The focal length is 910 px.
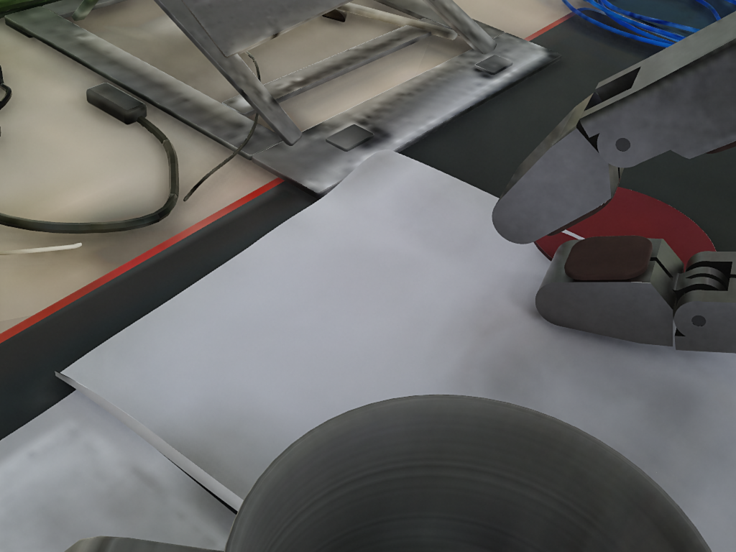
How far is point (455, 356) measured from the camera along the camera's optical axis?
1.119 ft

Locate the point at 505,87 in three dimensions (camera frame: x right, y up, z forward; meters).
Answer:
(0.079, 0.108, 0.521)

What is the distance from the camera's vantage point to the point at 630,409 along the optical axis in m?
0.330

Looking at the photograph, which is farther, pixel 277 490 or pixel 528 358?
pixel 528 358

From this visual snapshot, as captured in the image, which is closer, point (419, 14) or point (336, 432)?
point (336, 432)

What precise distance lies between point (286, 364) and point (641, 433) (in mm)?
128

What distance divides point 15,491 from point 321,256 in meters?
0.154

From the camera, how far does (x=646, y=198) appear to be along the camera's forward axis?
0.446m

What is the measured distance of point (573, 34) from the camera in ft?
1.986

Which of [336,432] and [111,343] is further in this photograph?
[111,343]

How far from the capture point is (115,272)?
357 mm

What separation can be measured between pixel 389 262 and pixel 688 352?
4.90 inches

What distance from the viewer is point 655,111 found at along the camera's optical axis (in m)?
0.298

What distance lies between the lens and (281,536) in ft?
0.562

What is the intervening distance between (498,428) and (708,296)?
179 mm

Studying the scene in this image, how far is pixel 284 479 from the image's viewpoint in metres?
0.165

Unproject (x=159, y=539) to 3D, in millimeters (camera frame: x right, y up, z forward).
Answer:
(-60, -76, 264)
